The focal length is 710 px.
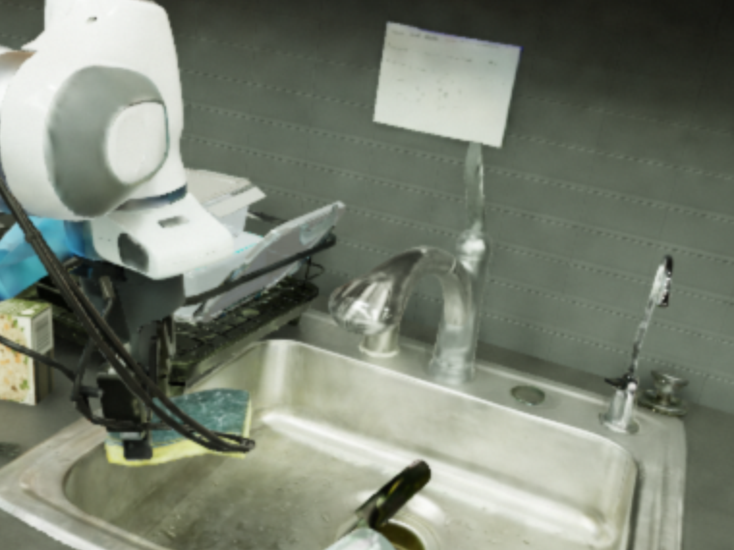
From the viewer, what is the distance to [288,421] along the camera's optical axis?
0.936 m

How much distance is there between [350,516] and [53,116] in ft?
1.897

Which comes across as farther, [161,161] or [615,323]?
[615,323]

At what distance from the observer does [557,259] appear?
0.901 metres

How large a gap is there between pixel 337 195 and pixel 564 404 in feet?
1.380

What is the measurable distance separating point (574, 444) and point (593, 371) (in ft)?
0.534

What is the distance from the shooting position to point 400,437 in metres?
0.886

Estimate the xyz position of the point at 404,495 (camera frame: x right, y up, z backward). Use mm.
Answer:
(45, -255, -826)

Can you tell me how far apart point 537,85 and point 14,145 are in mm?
633

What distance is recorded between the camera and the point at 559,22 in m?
0.821

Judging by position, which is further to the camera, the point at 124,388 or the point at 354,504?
the point at 354,504

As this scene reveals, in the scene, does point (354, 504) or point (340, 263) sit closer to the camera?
point (354, 504)

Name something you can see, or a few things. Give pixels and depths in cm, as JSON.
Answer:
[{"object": "tap spout", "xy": [352, 307], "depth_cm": 59.2}, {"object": "kitchen faucet", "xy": [476, 219], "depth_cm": 79.5}, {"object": "grey container lid", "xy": [261, 253], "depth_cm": 74.0}, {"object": "paper note", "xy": [431, 80], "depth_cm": 89.9}, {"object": "sink stopper", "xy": [659, 404], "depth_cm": 84.7}]

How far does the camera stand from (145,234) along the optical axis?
0.484 metres

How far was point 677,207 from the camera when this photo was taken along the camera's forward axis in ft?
2.706

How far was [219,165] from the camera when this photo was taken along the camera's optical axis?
1.069 meters

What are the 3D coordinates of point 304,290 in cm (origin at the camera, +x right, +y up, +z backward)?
(-8.3, -2.1, -95.8)

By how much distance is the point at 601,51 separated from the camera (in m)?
0.811
